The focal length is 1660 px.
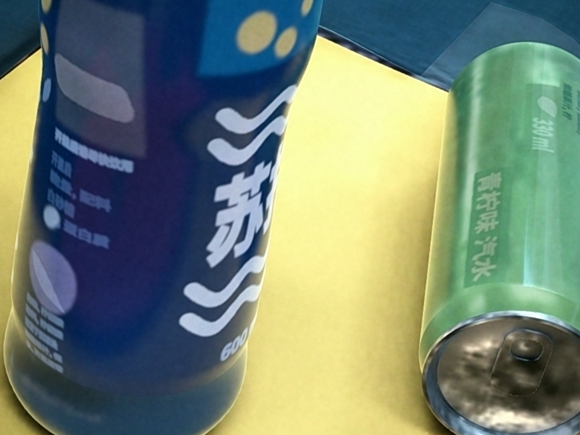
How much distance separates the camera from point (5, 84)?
589 millimetres

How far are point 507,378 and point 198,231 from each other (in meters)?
0.114

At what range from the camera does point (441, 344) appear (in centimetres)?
46.6

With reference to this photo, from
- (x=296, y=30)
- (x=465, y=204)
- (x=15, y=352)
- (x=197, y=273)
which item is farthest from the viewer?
(x=465, y=204)

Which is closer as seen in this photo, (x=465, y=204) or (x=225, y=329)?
(x=225, y=329)

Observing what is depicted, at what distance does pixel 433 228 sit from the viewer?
1.709ft

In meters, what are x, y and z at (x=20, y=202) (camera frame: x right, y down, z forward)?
(-0.088, -0.005, 0.540)

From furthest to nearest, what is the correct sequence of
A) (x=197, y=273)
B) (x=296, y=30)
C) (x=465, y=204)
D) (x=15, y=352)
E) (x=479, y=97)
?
(x=479, y=97) → (x=465, y=204) → (x=15, y=352) → (x=197, y=273) → (x=296, y=30)

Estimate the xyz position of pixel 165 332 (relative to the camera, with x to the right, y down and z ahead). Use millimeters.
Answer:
(-32, 30, 428)

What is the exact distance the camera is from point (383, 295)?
537 mm

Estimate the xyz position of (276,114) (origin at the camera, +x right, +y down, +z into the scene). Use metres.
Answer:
(-0.003, -0.025, 0.402)

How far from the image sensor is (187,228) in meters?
0.409

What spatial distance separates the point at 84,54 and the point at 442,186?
179 millimetres

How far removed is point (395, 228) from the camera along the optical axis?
565mm

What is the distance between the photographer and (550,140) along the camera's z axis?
520 millimetres

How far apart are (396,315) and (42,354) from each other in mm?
133

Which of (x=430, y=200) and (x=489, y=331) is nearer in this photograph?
(x=489, y=331)

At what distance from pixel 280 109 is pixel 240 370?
97 millimetres

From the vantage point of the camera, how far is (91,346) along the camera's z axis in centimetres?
43.2

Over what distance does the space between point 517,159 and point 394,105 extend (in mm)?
117

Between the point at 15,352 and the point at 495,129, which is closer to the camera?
the point at 15,352

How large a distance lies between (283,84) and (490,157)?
0.139 meters

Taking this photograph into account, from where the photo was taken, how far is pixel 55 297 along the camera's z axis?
429mm
